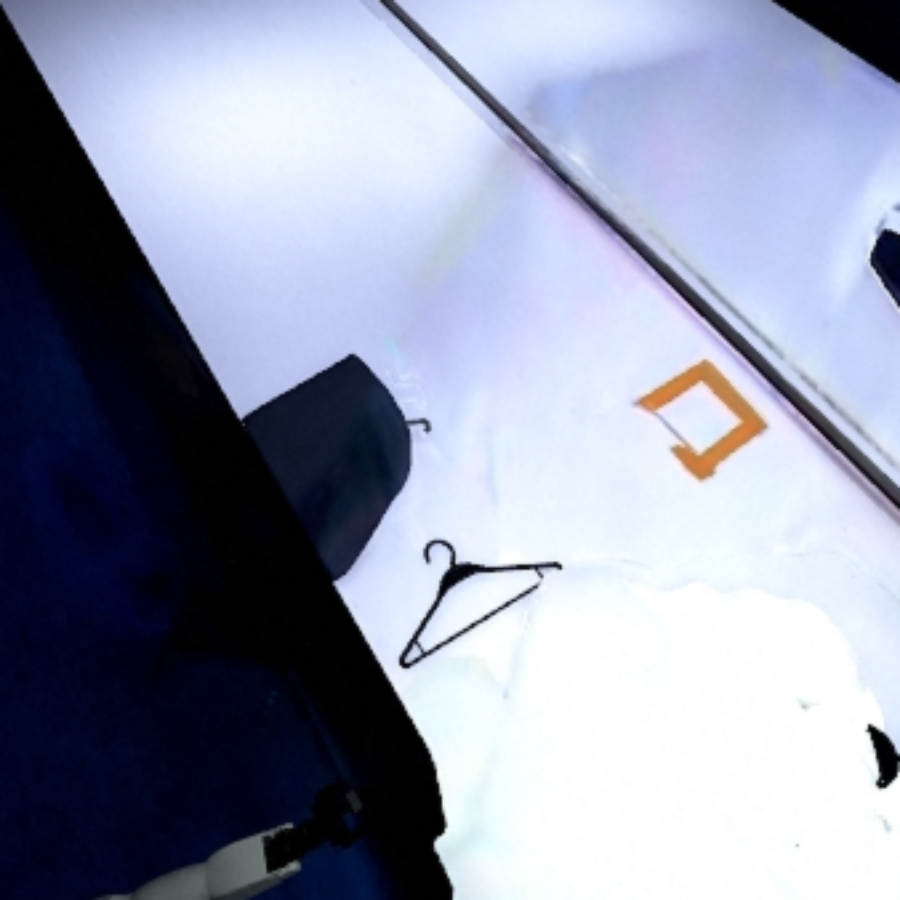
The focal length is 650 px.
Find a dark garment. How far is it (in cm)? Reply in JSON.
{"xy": [358, 464], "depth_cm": 158.7}
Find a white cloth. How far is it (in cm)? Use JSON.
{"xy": [757, 635], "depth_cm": 137.2}
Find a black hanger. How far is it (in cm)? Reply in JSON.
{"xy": [448, 584], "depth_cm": 149.8}
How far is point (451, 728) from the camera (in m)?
1.341
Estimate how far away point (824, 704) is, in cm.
126.8
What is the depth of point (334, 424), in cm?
164.7
